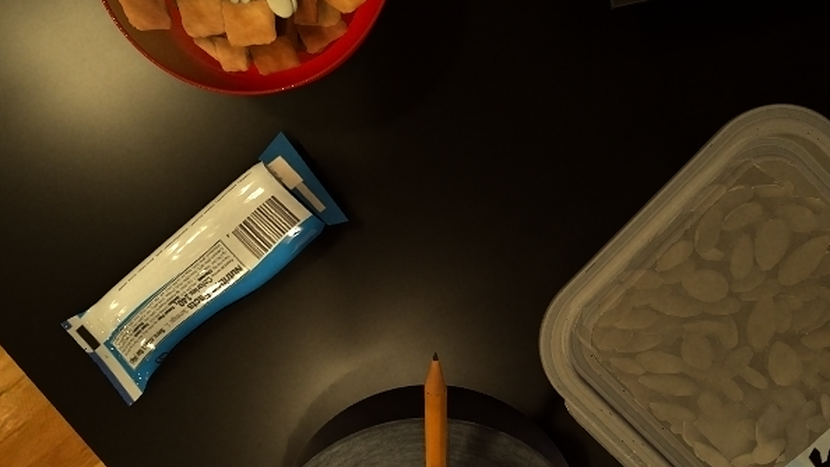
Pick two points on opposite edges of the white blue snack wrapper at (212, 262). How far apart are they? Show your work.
Physical size ~ 14.1 cm
Opposite edges: (96, 361), (314, 176)
Size in pixels = sqrt((314 - 96)**2 + (361 - 176)**2) = 286 px
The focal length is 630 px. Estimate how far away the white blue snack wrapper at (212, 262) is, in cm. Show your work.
Distance from the camera = focal length * physical size / size in pixels = 630 * 14.1 / 286 = 31.1 cm
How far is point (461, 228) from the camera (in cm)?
30.0
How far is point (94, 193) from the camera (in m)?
0.297
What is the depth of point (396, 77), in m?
0.292
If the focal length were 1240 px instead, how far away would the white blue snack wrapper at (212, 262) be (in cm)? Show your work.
Distance from the camera = focal length * physical size / size in pixels = 1240 * 14.1 / 286 = 61.1 cm
